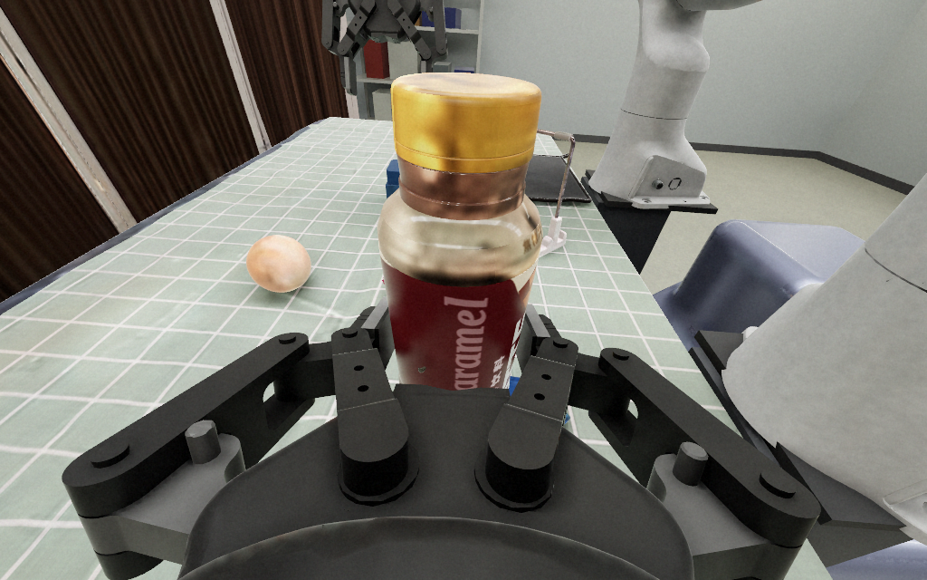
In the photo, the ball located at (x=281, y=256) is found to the left of the gripper.
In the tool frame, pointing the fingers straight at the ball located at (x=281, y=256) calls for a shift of 18.4 cm to the left and 1.1 cm down.
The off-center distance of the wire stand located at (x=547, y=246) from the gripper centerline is 11.7 cm to the right.
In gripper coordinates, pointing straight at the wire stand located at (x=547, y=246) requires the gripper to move down.
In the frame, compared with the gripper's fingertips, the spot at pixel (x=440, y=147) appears higher.
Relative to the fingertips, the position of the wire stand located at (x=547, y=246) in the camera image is higher.
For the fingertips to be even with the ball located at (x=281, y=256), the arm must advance 18.4 cm.
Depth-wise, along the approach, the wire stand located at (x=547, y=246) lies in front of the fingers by 30.6 cm.
